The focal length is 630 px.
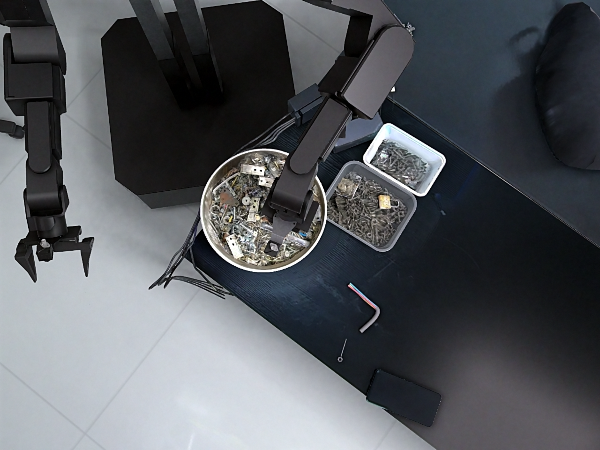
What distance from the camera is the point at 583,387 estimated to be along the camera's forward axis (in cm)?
141.0

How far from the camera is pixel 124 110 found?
2.02 m

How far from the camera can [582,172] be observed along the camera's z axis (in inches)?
59.11

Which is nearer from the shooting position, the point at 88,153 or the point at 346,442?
the point at 346,442

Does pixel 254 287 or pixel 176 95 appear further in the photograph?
pixel 176 95

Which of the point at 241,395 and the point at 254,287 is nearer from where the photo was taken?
the point at 254,287

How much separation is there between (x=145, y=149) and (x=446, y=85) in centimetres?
97.1

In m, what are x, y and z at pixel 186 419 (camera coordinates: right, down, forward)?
(-0.377, 0.649, 2.087)

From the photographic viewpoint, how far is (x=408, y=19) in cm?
157.0

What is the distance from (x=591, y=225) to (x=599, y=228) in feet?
0.06

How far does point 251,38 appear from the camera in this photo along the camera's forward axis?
2068 mm

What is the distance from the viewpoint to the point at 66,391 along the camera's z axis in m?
2.10

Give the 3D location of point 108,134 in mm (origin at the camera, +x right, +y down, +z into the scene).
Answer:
(-691, -328, 2266)

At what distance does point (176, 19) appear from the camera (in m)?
2.08

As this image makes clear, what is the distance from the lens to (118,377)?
2.11 meters

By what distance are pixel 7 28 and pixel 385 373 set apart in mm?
1912

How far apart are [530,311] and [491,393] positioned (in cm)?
20.9
